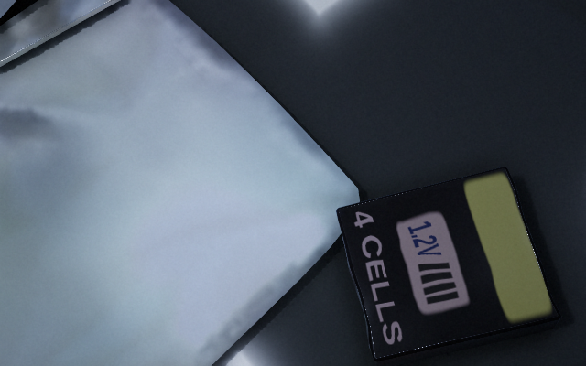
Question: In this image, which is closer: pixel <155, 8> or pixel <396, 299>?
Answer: pixel <396, 299>

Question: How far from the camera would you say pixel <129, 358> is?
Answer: 8.7 inches

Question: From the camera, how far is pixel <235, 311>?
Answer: 8.9 inches

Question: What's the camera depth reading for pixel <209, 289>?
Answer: 8.9 inches

